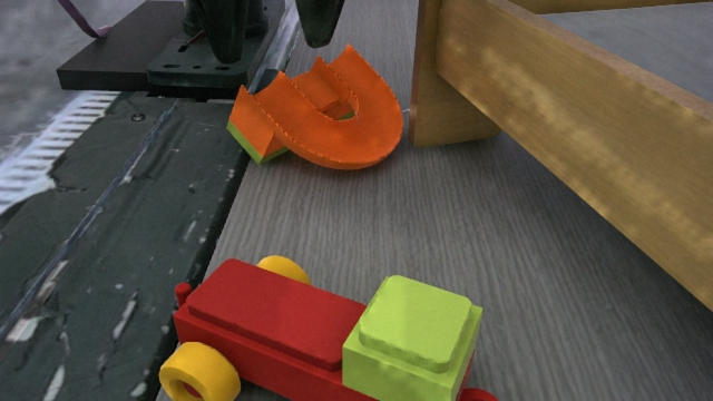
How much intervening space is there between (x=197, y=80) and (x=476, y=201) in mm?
206

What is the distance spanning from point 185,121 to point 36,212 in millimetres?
116

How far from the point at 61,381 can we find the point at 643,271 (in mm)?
245

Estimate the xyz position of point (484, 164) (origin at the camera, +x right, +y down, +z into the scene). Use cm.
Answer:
(7.7, -2.2, 32.4)

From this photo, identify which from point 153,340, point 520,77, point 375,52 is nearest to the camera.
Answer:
point 153,340

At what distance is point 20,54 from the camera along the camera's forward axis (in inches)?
17.42

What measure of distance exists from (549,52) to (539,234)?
0.10m

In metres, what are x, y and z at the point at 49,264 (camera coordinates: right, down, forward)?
(-0.134, 0.028, 0.235)

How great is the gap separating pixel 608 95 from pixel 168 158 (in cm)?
23.7

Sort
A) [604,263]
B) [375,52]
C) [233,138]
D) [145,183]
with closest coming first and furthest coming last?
[604,263]
[145,183]
[233,138]
[375,52]

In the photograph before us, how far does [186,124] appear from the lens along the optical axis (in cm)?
35.3

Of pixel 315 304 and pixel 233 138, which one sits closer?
pixel 315 304

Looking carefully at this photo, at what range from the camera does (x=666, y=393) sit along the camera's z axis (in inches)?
7.66

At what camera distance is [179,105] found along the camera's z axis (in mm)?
376

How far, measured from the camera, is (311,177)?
30.8 centimetres

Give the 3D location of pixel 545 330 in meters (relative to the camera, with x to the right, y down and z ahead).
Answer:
(0.076, 0.052, 0.218)

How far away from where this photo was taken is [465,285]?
0.781 feet

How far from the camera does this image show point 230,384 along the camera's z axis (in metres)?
0.17

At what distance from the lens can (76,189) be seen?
282 millimetres

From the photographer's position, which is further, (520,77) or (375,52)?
(375,52)

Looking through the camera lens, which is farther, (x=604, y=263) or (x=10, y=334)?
(x=604, y=263)

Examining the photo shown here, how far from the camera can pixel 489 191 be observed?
0.985 feet

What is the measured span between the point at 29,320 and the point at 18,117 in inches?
7.53
